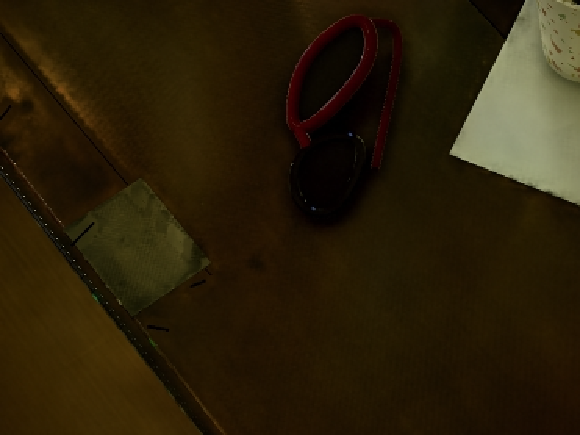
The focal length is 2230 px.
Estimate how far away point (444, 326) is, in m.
1.412
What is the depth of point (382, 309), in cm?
141.9
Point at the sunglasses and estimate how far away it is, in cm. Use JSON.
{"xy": [325, 179], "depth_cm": 145.7}
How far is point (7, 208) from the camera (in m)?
2.396
